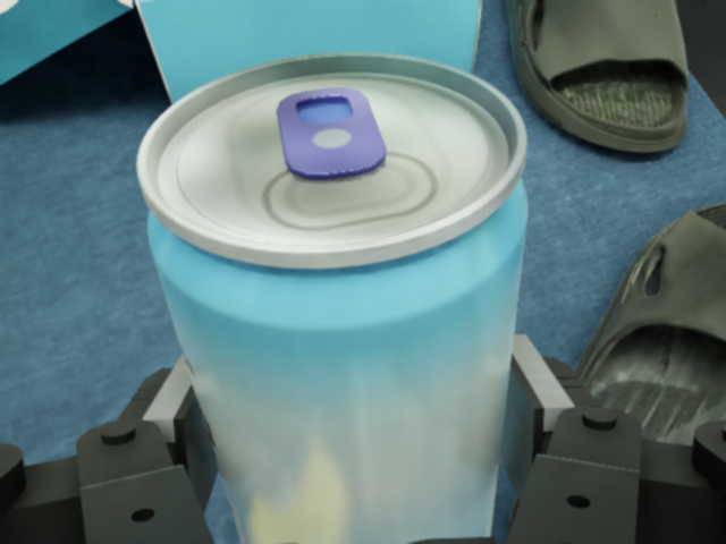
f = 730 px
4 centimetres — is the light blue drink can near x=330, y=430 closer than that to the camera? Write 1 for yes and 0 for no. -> 0
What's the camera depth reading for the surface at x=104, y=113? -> 50.0 centimetres
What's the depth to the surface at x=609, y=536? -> 7.3 centimetres
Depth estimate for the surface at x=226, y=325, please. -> 9.2 centimetres
